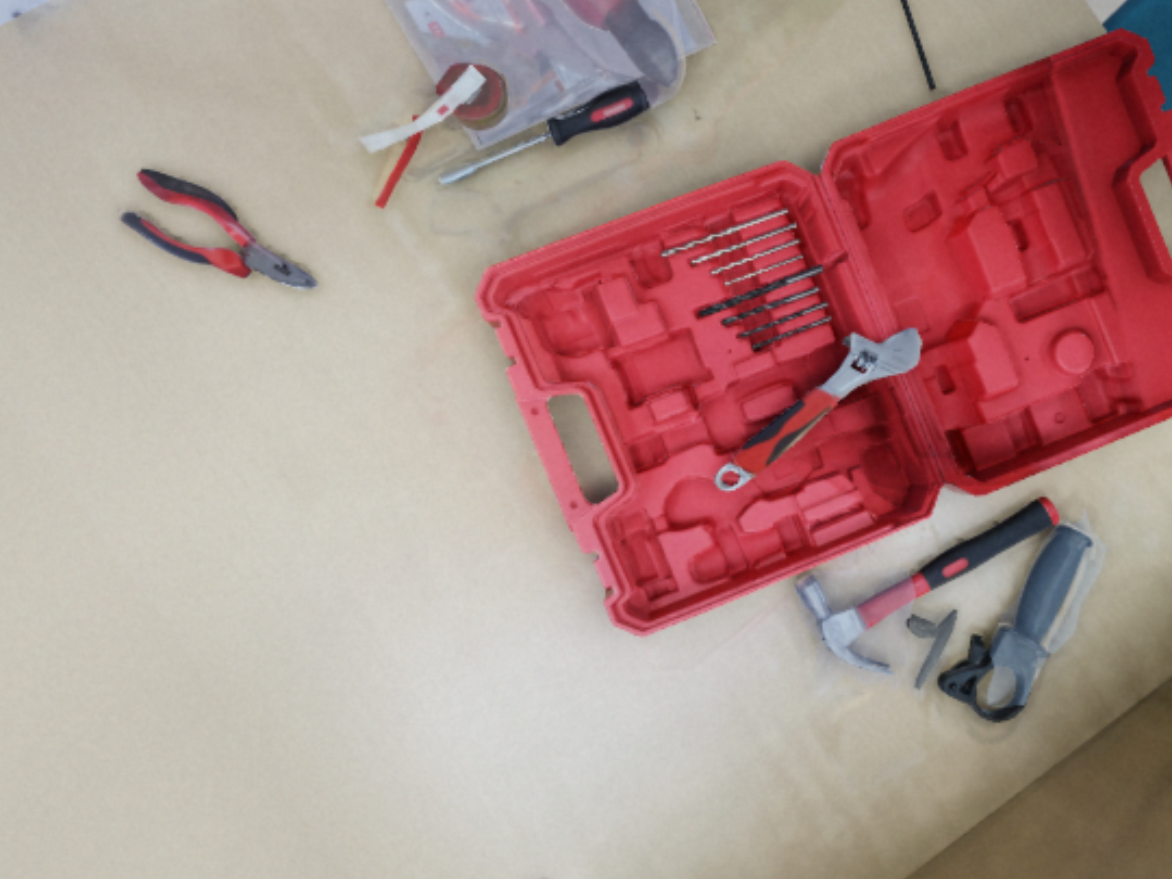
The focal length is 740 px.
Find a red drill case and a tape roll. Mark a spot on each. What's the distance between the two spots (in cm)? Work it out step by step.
Red drill case: at (1049, 179), depth ≈ 59.2 cm
Tape roll: at (463, 77), depth ≈ 57.4 cm
Gap across the image ≈ 47.2 cm
Depth gap = 59.2 − 57.4 = 1.8 cm
Total distance = √(gap across the image² + depth gap²) = √(47.2² + 1.8²) = 47.2 cm
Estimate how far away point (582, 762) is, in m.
0.608
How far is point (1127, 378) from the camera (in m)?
0.595
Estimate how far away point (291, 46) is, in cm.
60.4
